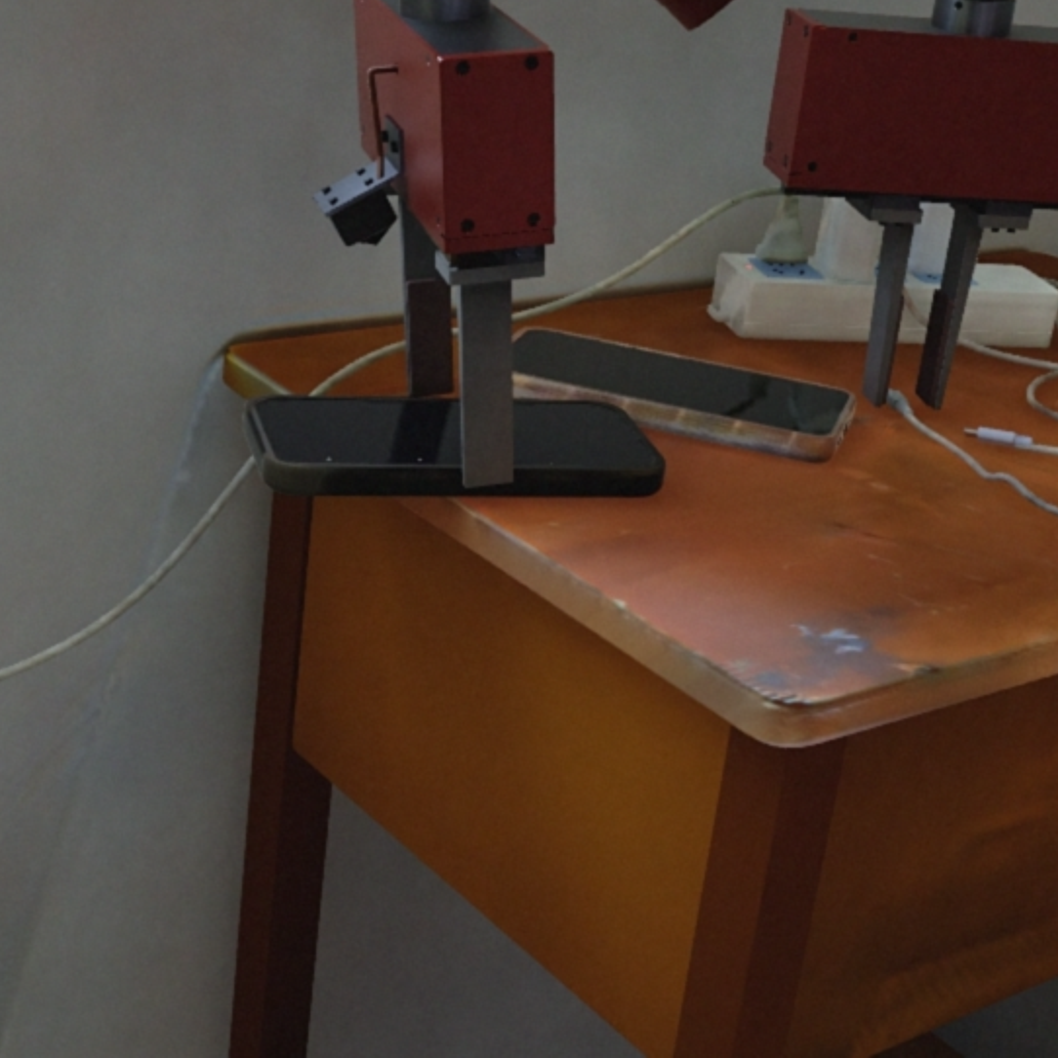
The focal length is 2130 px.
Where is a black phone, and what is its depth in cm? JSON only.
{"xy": [557, 434], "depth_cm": 92.2}
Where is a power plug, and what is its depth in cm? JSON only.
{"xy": [783, 237], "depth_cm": 113.2}
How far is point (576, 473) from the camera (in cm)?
88.5
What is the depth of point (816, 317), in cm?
112.4
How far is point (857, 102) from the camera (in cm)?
95.3
